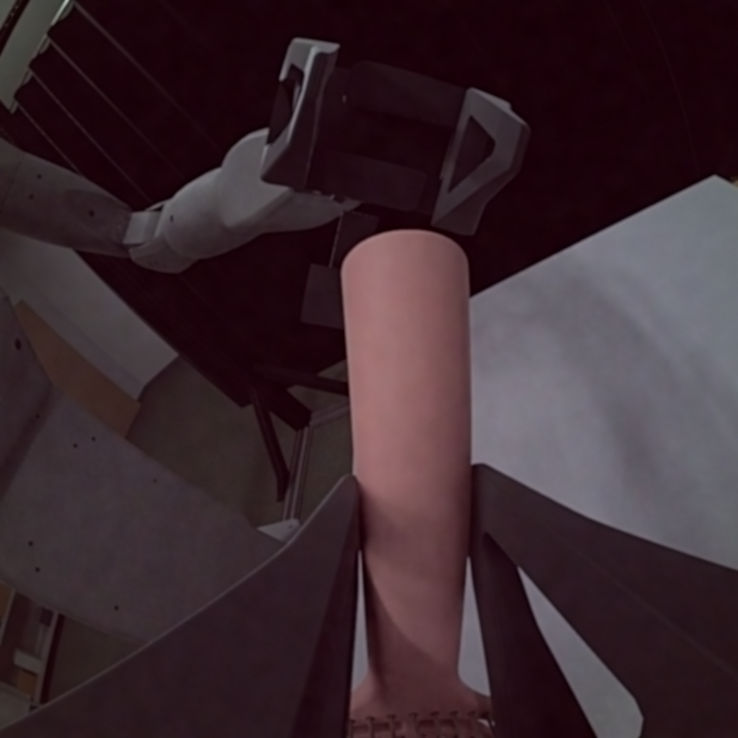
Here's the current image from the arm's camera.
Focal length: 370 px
In this image, the depth of the pink hairbrush at [396, 524] is roughly six centimetres.
In this image, the depth of the surface at [376, 184] is roughly fifteen centimetres.
In this image, the depth of the surface at [612, 261] is roughly twenty-nine centimetres.
